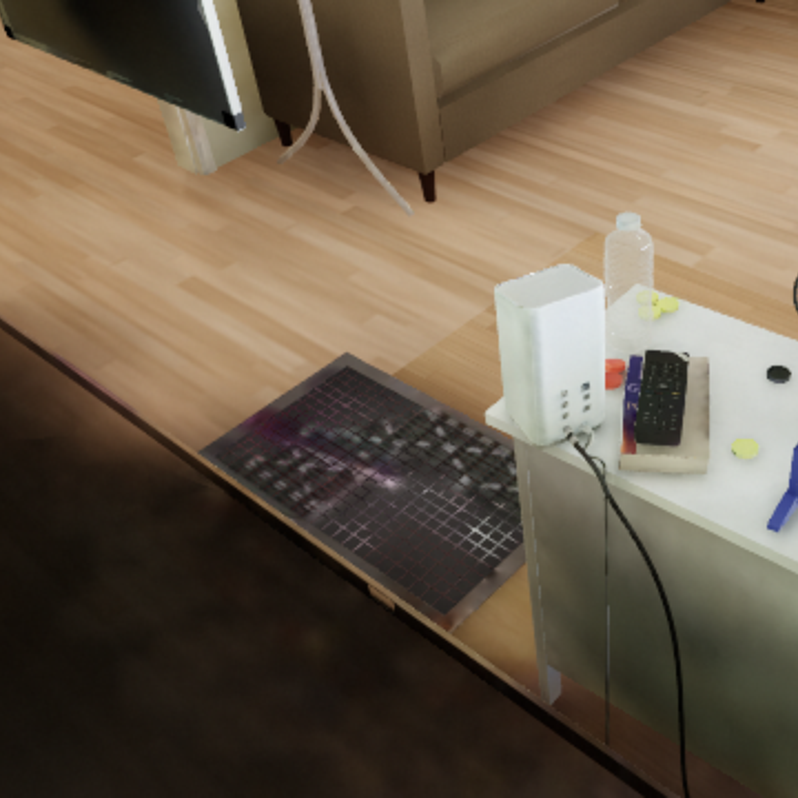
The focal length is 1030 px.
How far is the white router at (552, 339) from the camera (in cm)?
126.0
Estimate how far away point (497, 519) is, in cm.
202.5
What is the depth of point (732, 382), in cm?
134.4
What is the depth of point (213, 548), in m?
2.016
